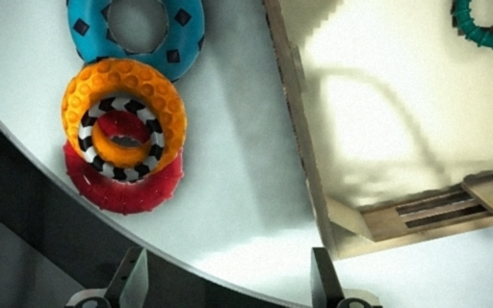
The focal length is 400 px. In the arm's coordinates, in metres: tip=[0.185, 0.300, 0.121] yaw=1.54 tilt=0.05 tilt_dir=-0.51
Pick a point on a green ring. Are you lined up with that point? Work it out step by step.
Green ring: pixel (474, 32)
Where the gripper would land: (241, 147)
Offset right in the image: about 0.163 m
Offset up in the image: about 0.093 m
Image right, in the arm's axes = (cos(yaw), sin(yaw)) = (cos(1.54), sin(1.54)) = (0.031, 1.000)
Image up, in the arm's axes = (-sin(yaw), cos(yaw)) = (-1.000, 0.031)
Move = offset right * image right + offset up * image up = 0.163 * (0.031, 1.000) + 0.093 * (-1.000, 0.031) = (-0.088, 0.166) m
New position = tip + move = (0.185, 0.300) + (-0.088, 0.166) = (0.097, 0.466) m
Distance to move = sqrt((-0.088)^2 + 0.166^2) = 0.188 m
Lined up (within 0.02 m)? 0.188 >= 0.02, so no
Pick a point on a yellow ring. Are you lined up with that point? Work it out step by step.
Yellow ring: pixel (149, 92)
Where the gripper would land: (241, 147)
Offset right in the image: about -0.060 m
Offset up in the image: about 0.054 m
Image right, in the arm's axes = (cos(yaw), sin(yaw)) = (cos(1.54), sin(1.54)) = (0.031, 1.000)
Image up, in the arm's axes = (-sin(yaw), cos(yaw)) = (-1.000, 0.031)
Move = offset right * image right + offset up * image up = -0.060 * (0.031, 1.000) + 0.054 * (-1.000, 0.031) = (-0.056, -0.058) m
New position = tip + move = (0.185, 0.300) + (-0.056, -0.058) = (0.129, 0.242) m
Distance to move = sqrt((-0.056)^2 + (-0.058)^2) = 0.081 m
Lined up (within 0.02 m)? 0.081 >= 0.02, so no
